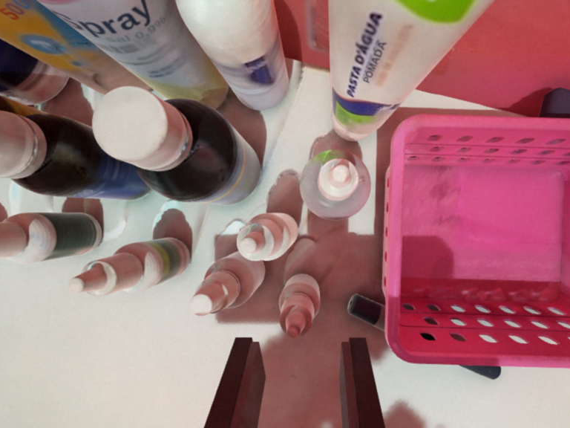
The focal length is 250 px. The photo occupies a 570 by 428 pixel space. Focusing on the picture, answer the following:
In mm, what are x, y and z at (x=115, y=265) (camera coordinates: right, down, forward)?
(-82, 26, 138)

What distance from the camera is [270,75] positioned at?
0.480ft

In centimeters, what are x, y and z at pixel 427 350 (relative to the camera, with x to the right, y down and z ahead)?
(7.3, 6.9, 11.7)

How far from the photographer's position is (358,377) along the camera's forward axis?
0.276 ft

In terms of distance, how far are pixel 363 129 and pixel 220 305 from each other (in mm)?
125

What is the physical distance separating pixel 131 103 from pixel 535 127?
177 millimetres

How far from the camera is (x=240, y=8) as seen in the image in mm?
103

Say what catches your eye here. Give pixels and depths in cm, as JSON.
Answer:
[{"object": "dropper bottle", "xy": [45, 245], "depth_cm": 16.7}, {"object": "white bottle", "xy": [223, 38], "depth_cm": 11.1}, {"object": "pink plastic basket", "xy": [487, 252], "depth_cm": 16.2}]

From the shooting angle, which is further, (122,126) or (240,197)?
(240,197)

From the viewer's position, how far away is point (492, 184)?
0.162 meters

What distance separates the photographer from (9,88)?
0.609 feet

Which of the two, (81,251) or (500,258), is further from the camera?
(81,251)

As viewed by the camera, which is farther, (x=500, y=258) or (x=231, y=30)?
(x=500, y=258)

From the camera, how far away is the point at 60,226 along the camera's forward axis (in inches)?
6.91

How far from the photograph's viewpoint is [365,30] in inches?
3.31

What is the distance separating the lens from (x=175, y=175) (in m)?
0.118

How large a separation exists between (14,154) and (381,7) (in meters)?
0.152

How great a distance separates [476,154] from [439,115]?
0.184 ft
